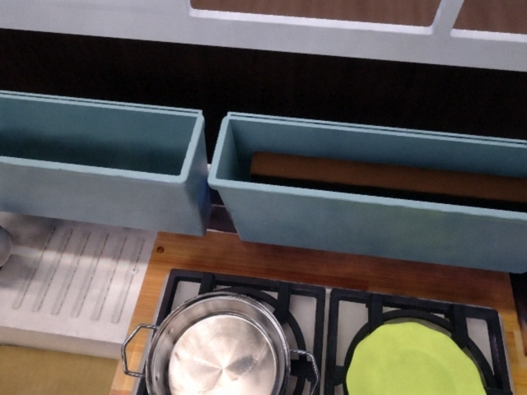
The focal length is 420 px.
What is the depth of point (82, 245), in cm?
39.8
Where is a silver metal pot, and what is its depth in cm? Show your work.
Location: (221, 334)
Edge pixels: (123, 343), (287, 343)
Size in the image = 287 − 123 = 164 px
Physical size ≈ 11.6 cm
Depth = focal length × physical size / size in the image = 420 × 11.6 / 164 = 29.7 cm
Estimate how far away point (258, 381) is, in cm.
30.3
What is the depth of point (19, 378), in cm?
42.5
